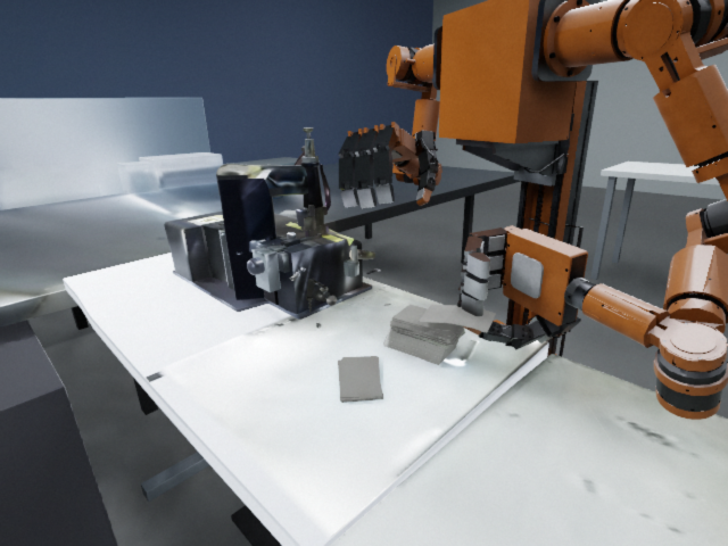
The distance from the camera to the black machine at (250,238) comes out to 90.0cm.
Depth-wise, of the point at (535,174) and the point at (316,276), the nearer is the point at (316,276).
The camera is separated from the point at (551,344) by 138.6cm.
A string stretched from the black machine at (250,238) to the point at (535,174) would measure 78.2cm.
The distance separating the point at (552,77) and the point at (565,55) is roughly 5.0cm.
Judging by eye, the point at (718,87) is 60.9cm from the camera.
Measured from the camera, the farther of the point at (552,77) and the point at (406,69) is the point at (406,69).
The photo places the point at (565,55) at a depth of 82.4cm.
